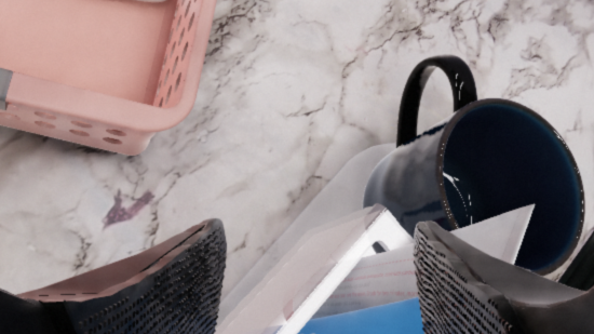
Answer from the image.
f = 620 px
how far left-right is the clear plastic box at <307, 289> relative to the hand
In mm, please. Positive means right.
-8
How far ahead along the tool axis is the clear plastic box from the TCP in mm?
45
would 60 mm of forward travel leave the gripper short of the spot at <562, 155>
yes
